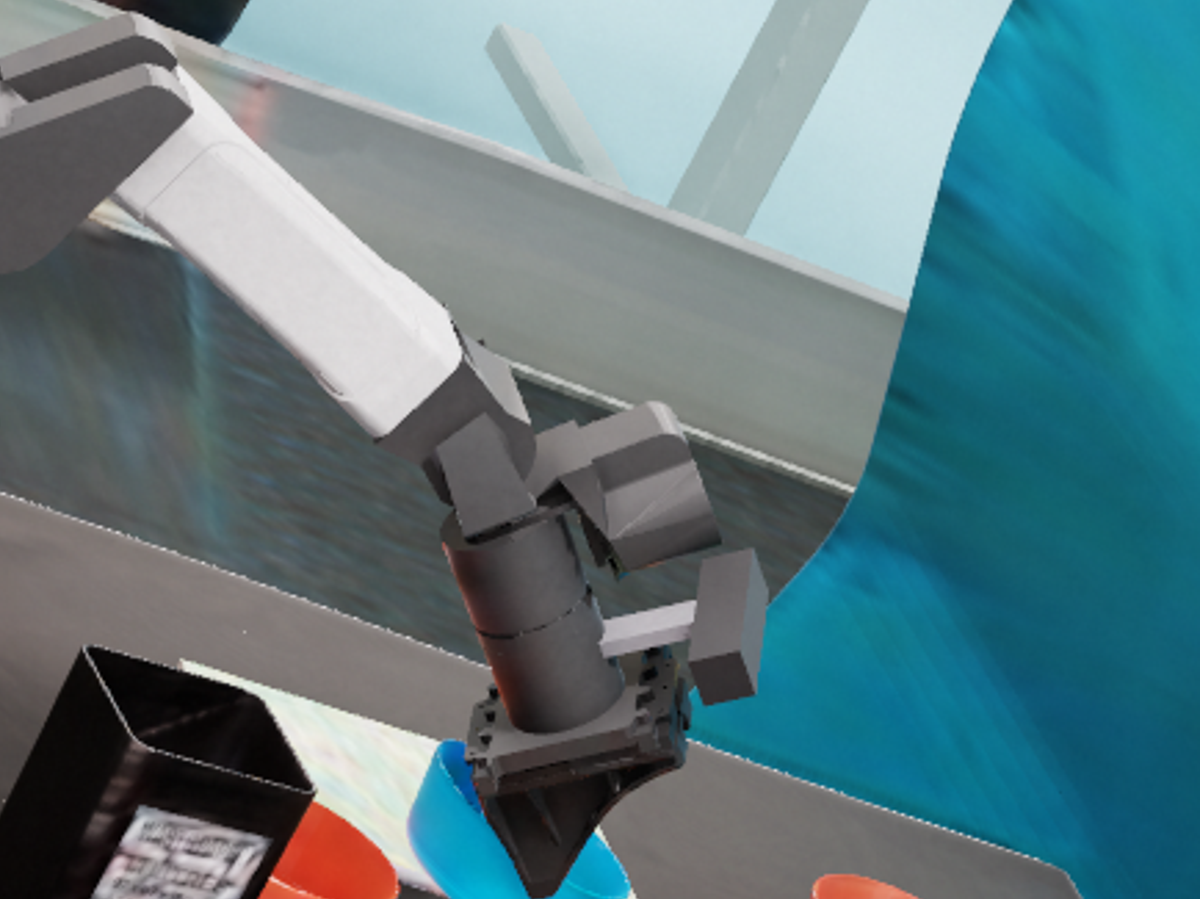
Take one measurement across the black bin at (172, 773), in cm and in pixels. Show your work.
True size ≈ 12.7 cm
Edge pixels: (18, 777), (259, 895)
Apparent size = √((259 - 18)² + (895 - 777)²) = 268 px
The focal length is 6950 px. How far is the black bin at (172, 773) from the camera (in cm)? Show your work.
Distance from the camera = focal length × true size / apparent size = 6950 × 12.7 / 268 = 329.3 cm
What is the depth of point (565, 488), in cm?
318.3
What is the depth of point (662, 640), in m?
3.21
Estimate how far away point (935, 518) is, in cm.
426.6
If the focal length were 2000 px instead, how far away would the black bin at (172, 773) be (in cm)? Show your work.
Distance from the camera = focal length × true size / apparent size = 2000 × 12.7 / 268 = 94.8 cm
